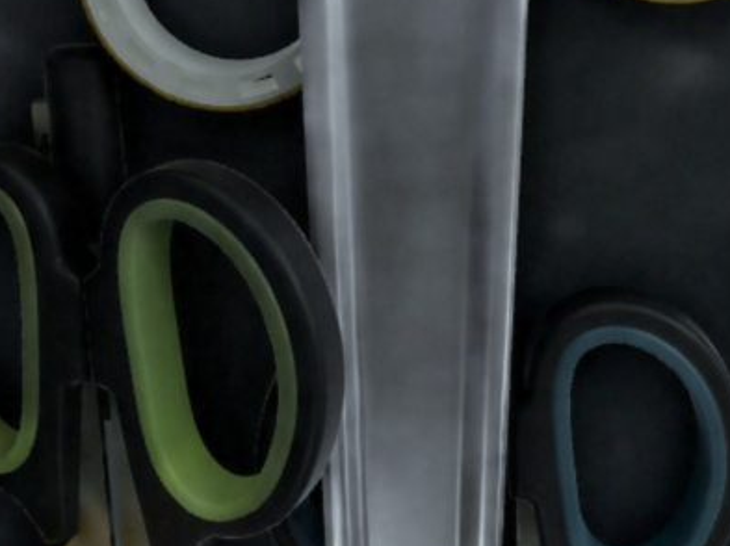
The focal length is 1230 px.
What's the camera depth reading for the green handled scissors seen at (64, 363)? 6.2 inches
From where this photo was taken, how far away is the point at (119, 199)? 5.8 inches
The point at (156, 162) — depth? 6.6 inches
